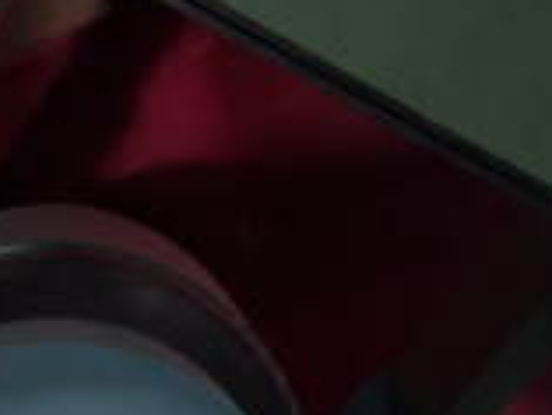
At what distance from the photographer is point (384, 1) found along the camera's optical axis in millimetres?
144

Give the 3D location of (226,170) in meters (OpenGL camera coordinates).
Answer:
(-0.010, 0.007, -0.238)

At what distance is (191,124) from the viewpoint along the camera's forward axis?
236mm

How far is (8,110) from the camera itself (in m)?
0.229

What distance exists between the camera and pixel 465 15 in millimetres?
145

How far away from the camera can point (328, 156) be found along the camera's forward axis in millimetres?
242

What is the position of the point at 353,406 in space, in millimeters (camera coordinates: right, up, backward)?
(12, -33, -201)

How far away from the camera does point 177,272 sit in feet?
0.592

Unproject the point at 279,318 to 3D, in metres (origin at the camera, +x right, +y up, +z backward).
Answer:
(0.000, -0.022, -0.244)

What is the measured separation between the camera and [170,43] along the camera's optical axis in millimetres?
233

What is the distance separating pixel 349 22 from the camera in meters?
0.145

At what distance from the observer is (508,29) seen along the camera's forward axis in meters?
0.146
